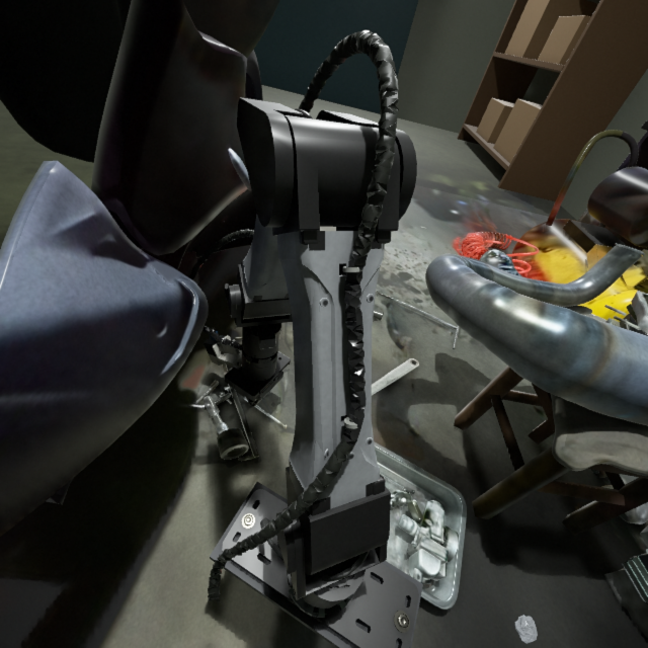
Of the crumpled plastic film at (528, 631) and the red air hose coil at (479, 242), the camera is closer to the crumpled plastic film.
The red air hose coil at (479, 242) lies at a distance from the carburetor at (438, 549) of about 106 centimeters.
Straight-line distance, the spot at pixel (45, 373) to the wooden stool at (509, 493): 58 centimeters.
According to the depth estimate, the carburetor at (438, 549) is 46 centimeters from the camera.
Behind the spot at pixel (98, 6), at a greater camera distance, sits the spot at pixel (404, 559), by 17 centimeters.
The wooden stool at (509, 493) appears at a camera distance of 49 centimeters.
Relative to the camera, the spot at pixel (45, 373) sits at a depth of 17 centimeters.
